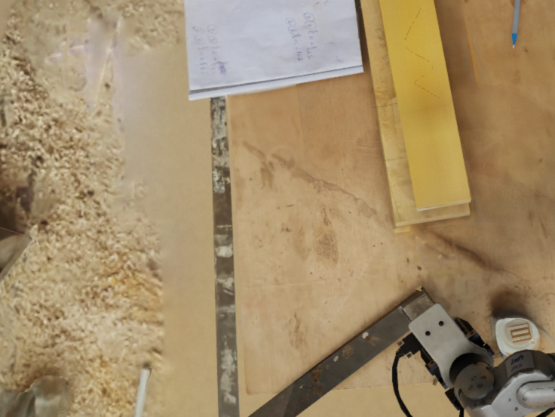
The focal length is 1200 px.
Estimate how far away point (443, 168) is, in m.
1.511
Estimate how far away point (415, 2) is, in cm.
155.1
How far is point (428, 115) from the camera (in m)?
1.525
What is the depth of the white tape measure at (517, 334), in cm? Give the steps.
Real span ~ 5.2 cm
Opposite edges: (496, 339), (538, 330)
Apparent span = sqrt((538 - 496)**2 + (339 - 330)**2) = 43 px
Distance from the camera = focal length * real span / apparent span = 1200 * 5.2 / 43 = 145.1 cm
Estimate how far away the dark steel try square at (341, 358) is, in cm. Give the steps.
Real span ~ 3.7 cm
Opposite edges: (335, 350), (352, 373)
Apparent span = sqrt((352 - 335)**2 + (373 - 350)**2) = 29 px
Distance from the camera = focal length * real span / apparent span = 1200 * 3.7 / 29 = 153.1 cm
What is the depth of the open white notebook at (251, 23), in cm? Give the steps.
Real span ~ 23.3 cm
Opposite edges: (185, 33), (355, 8)
Apparent span = sqrt((355 - 185)**2 + (33 - 8)**2) = 172 px
Distance from the camera = focal length * real span / apparent span = 1200 * 23.3 / 172 = 162.6 cm
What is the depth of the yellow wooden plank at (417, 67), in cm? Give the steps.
Real span ~ 6.8 cm
Opposite edges: (392, 72), (445, 63)
Apparent span = sqrt((445 - 392)**2 + (72 - 63)**2) = 54 px
Distance from the camera = focal length * real span / apparent span = 1200 * 6.8 / 54 = 151.1 cm
